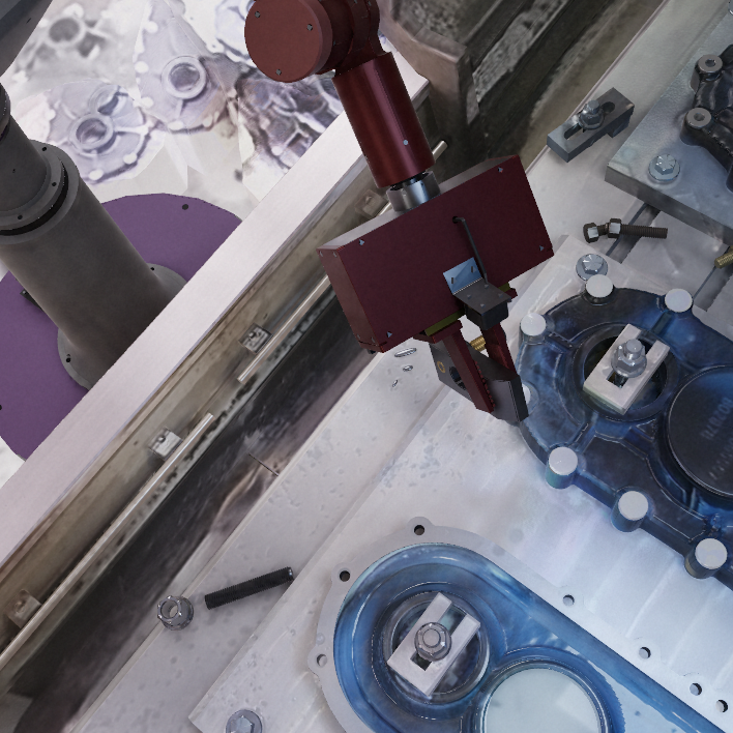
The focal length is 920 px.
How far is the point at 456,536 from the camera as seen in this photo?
80.8 cm

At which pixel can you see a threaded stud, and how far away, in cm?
(262, 584), 86.7 cm

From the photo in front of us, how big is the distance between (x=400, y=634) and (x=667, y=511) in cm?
25.7

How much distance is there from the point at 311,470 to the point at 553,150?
0.439 meters

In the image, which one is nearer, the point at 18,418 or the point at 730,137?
the point at 730,137

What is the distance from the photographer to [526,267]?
69.9cm

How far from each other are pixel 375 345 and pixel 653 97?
0.581 meters

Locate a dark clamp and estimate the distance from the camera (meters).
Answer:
[613,115], 1.002 meters

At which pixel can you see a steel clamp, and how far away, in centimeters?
[459, 637], 76.3 centimeters

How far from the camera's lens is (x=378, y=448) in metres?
0.923

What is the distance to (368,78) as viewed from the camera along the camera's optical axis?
24.83 inches

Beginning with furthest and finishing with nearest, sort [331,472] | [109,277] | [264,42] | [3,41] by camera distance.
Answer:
[109,277] → [331,472] → [3,41] → [264,42]

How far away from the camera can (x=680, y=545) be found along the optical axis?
2.624 feet

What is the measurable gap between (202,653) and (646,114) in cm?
75.1

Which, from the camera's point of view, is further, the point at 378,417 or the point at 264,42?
the point at 378,417

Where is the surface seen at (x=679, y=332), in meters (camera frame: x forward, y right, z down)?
(0.862, 0.293, -0.031)

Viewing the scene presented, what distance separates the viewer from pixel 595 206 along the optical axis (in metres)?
1.006

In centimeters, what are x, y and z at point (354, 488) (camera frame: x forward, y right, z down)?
(91.0, -1.2, 12.0)

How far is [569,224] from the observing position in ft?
3.283

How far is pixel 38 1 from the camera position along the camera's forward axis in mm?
779
